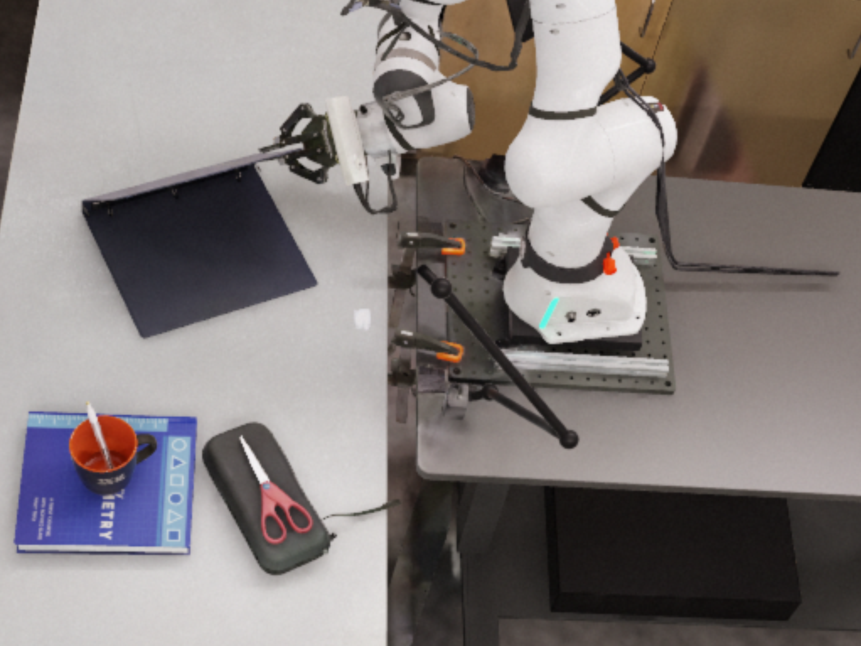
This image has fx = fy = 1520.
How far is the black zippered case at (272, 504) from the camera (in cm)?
227.0
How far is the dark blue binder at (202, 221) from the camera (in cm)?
232.1
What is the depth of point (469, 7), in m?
3.101
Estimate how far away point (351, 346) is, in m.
2.372
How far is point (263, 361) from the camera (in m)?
2.329
